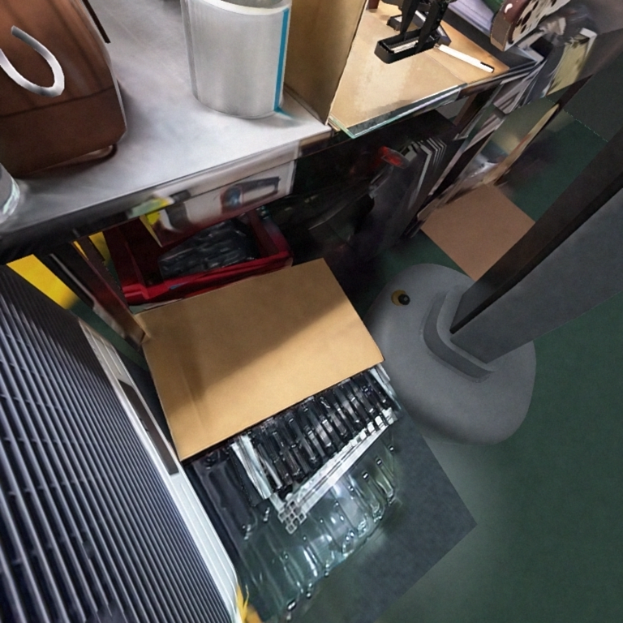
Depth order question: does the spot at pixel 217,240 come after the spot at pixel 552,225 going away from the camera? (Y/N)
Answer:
Y
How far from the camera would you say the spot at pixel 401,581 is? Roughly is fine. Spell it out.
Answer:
twenty-two inches
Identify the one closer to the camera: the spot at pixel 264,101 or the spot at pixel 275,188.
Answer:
the spot at pixel 264,101
